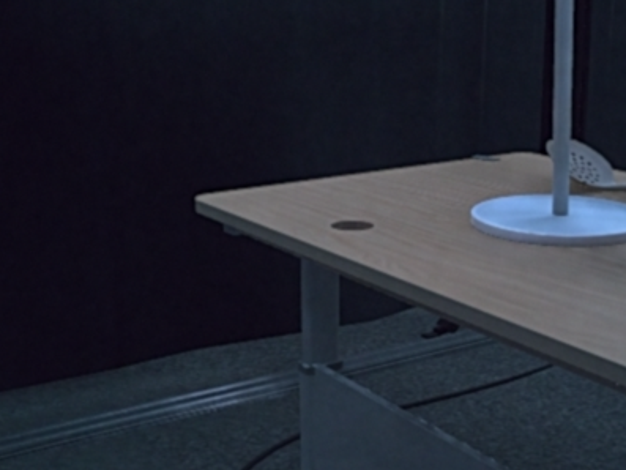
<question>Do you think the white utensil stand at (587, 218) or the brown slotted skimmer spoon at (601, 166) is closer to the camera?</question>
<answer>white utensil stand</answer>
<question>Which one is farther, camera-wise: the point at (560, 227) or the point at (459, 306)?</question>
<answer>point at (560, 227)</answer>
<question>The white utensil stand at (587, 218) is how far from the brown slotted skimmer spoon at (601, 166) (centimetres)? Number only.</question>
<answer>28</answer>
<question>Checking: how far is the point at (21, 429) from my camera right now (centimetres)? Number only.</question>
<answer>219</answer>
